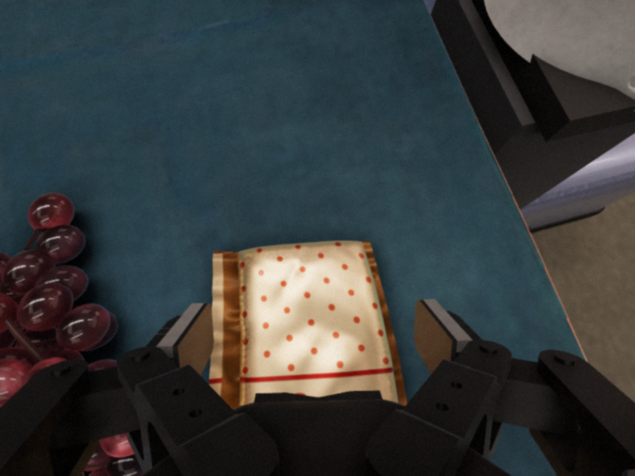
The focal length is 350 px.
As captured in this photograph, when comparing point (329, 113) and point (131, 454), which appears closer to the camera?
point (131, 454)

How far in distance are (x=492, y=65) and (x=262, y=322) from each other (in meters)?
0.231

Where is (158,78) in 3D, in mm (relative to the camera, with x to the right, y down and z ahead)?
(-106, -106, 231)

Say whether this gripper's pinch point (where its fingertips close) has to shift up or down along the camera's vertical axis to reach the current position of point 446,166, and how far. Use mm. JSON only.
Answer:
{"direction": "up", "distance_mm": 78}

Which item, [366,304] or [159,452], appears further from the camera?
[366,304]

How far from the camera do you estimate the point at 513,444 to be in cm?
16.9

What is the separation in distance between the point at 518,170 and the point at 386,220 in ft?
0.591

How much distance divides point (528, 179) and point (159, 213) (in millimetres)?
332

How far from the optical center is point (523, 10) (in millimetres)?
210

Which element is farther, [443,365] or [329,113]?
[329,113]

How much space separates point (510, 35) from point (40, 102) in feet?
0.996

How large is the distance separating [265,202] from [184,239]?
1.99 inches

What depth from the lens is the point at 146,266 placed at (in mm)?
193

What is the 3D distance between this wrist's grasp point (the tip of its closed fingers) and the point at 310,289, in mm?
13

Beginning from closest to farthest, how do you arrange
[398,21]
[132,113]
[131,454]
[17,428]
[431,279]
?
[17,428] < [131,454] < [431,279] < [132,113] < [398,21]

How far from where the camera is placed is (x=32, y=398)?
82 mm

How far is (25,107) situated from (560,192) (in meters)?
0.724

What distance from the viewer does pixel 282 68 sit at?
235 mm

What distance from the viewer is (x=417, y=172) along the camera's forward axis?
213mm

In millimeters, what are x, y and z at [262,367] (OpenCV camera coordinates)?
(-24, 56, 152)

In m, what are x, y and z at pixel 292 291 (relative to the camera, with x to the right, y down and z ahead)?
(-0.012, 0.025, 0.160)

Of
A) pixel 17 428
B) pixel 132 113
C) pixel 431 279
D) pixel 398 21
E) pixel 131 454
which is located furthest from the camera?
pixel 398 21

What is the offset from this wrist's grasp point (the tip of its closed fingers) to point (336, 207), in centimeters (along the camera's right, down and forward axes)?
(1.2, -5.2, 5.2)

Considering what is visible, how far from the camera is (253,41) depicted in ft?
0.793

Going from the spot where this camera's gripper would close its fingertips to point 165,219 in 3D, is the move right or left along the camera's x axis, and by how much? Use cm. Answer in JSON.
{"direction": "left", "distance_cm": 8.6}

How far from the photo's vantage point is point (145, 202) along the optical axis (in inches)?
8.03

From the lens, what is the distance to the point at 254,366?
153 mm
